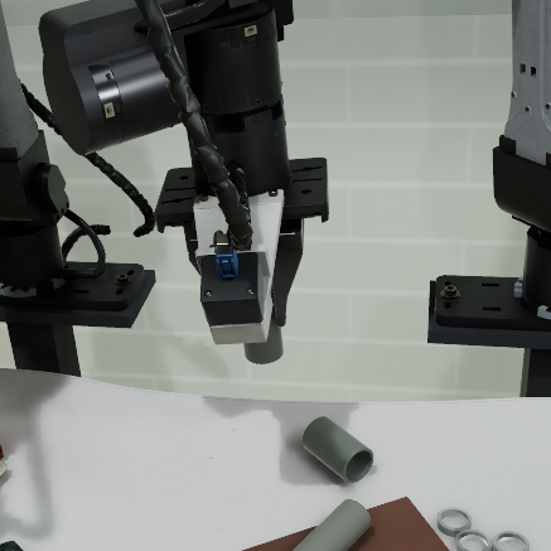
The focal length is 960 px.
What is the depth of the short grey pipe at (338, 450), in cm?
62.7
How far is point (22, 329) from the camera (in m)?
0.883
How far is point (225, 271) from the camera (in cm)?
48.7
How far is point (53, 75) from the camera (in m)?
0.497
